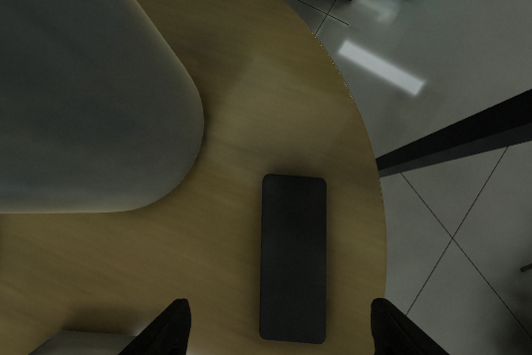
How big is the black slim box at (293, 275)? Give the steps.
True size ≈ 11.7 cm
Endpoints: (292, 341), (295, 175)
Size in pixels = √((295 - 292)² + (341 - 175)²) = 166 px
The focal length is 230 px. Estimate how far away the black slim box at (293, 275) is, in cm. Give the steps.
Distance = focal length × true size / size in pixels = 230 × 11.7 / 166 = 16.2 cm
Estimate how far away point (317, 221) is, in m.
0.168
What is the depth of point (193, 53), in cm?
20.4
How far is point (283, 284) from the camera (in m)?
0.168
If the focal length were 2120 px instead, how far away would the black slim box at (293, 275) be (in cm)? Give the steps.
Distance = focal length × true size / size in pixels = 2120 × 11.7 / 166 = 149.4 cm
